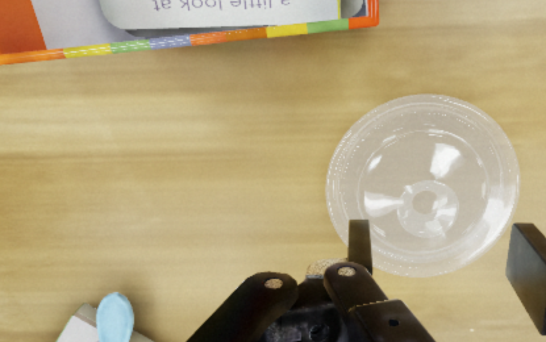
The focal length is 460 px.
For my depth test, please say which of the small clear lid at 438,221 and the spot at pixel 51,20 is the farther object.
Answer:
small clear lid at 438,221
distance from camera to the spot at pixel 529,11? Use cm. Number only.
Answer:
19.5
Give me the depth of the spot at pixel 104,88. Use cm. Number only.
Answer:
24.2
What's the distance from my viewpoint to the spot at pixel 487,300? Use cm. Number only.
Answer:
23.8
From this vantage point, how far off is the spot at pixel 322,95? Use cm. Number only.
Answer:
22.3
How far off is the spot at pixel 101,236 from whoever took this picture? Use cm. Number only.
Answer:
26.8
